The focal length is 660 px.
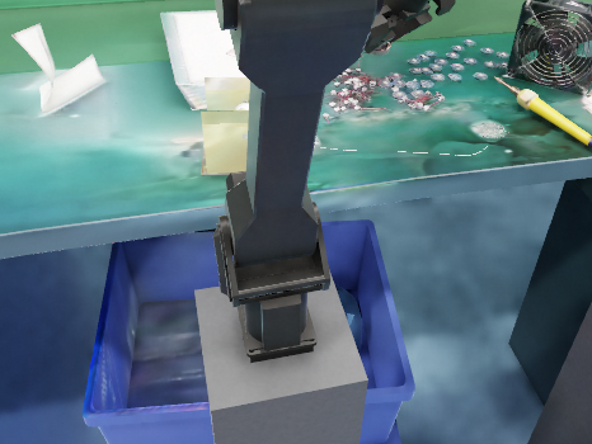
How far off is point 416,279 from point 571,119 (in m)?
0.835

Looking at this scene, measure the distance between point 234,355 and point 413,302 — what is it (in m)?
1.080

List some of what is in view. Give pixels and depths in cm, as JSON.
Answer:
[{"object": "black fume extractor fan", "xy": [555, 46], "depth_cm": 93.9}, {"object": "yellow soldering iron", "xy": [532, 98], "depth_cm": 91.0}]

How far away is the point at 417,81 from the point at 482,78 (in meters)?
0.101

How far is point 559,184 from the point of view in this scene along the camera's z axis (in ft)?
6.522

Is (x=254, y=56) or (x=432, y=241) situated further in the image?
(x=432, y=241)

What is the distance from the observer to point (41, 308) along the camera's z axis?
161.2 cm

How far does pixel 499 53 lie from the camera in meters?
1.049

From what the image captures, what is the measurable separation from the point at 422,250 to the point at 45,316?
95.6cm

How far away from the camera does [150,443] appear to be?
1.076 m

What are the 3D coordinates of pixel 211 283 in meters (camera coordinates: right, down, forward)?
(-0.172, 0.126, 1.370)

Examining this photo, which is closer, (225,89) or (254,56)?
(254,56)

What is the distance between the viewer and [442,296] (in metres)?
1.649

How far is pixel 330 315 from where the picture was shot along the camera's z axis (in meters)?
0.649

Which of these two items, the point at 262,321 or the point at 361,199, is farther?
the point at 361,199

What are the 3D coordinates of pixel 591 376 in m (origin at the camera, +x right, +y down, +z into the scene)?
(0.395, 0.207, 0.874)

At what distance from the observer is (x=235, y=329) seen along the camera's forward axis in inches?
25.05

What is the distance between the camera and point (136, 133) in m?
0.871
